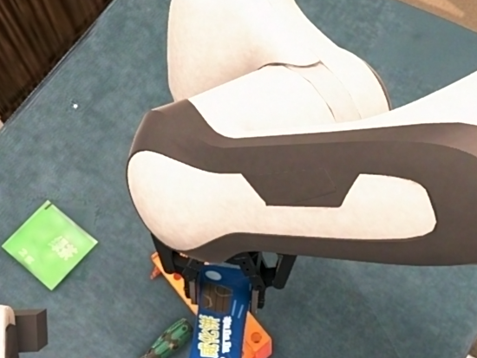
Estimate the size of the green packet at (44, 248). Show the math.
Real size ≈ 8.5 cm
Endpoints: (26, 267), (71, 220)
Apparent size = sqrt((71 - 26)^2 + (267 - 220)^2) = 65 px
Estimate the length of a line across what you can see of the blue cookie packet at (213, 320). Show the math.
Real size ≈ 4.8 cm
Endpoints: (196, 318), (245, 325)
Apparent size = sqrt((245 - 196)^2 + (325 - 318)^2) = 49 px
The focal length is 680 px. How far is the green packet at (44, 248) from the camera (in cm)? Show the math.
Distance from the camera = focal length * real size / apparent size = 680 * 8.5 / 65 = 88.9 cm
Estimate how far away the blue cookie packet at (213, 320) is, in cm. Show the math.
Distance from the camera = focal length * real size / apparent size = 680 * 4.8 / 49 = 66.6 cm
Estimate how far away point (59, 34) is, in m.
1.543
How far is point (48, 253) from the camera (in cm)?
89.6
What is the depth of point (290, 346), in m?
0.837
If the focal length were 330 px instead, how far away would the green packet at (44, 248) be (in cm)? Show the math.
Distance from the camera = focal length * real size / apparent size = 330 * 8.5 / 65 = 43.2 cm
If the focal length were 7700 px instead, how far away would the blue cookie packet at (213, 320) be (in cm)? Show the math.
Distance from the camera = focal length * real size / apparent size = 7700 * 4.8 / 49 = 754.3 cm
